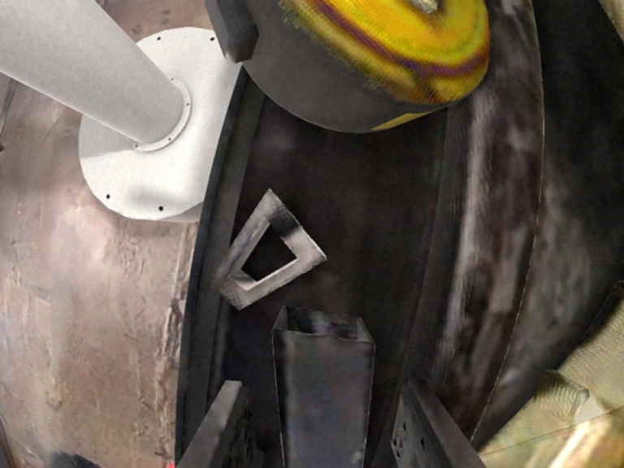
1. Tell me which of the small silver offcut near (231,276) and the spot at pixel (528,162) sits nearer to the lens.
The spot at pixel (528,162).
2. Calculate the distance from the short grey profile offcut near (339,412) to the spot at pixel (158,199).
67.6 centimetres.
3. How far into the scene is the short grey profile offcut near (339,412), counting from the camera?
7.4 centimetres.
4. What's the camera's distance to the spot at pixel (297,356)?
7.4 centimetres.
